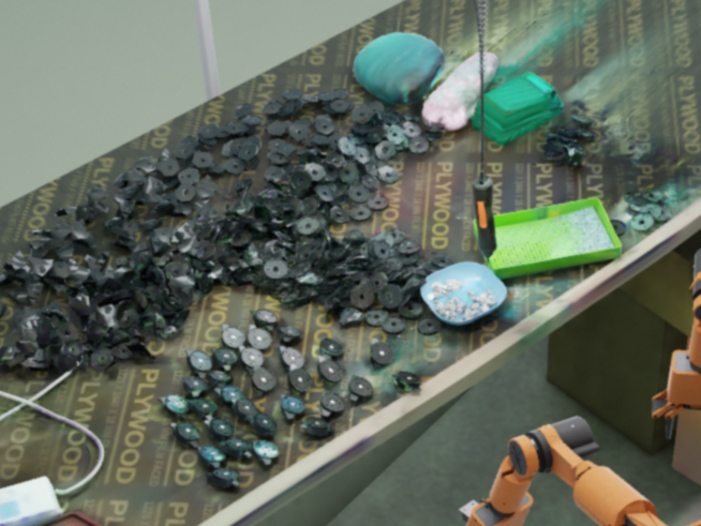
Q: Estimate the camera's range to pixel (531, 222). In meters, please. Number only.
A: 3.10
Q: What's nearer the camera in this picture, pixel (548, 123) or pixel (56, 454)?
A: pixel (56, 454)
Q: depth of pixel (41, 215)
In meters, please. Number only.
A: 3.21
Q: how far away is pixel (228, 264) from the camera in this shot
In meters, please. Number only.
A: 3.01
Q: What distance separates pixel (11, 249) from the camera? In meters, please. Number only.
A: 3.14
Q: For this image, determine the depth of pixel (301, 340). In meters, please. Number only.
A: 2.91
Q: Can you estimate how far pixel (41, 215) is from pixel (531, 222)? In meters, please. Number only.
A: 0.96
Q: How much is the distance from pixel (56, 454) to pixel (548, 123)? In meters, please. Number only.
A: 1.24
